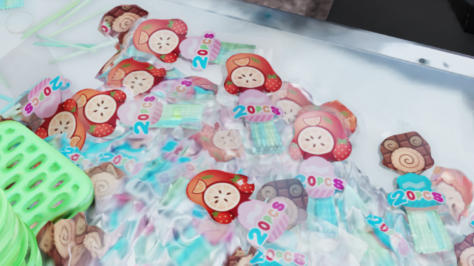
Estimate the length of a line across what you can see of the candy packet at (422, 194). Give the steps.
Real size: about 5.6 cm
Edge pixels: (388, 204), (444, 188)
Apparent size = sqrt((444 - 388)^2 + (204 - 188)^2) = 58 px
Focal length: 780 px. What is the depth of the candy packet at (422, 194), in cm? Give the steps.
Depth = focal length * real size / apparent size = 780 * 5.6 / 58 = 75.3 cm
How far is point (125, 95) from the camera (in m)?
0.787
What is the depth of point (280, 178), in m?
0.700
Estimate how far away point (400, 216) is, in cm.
69.2
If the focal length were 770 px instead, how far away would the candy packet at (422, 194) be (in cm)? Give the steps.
Depth = focal length * real size / apparent size = 770 * 5.6 / 58 = 74.3 cm
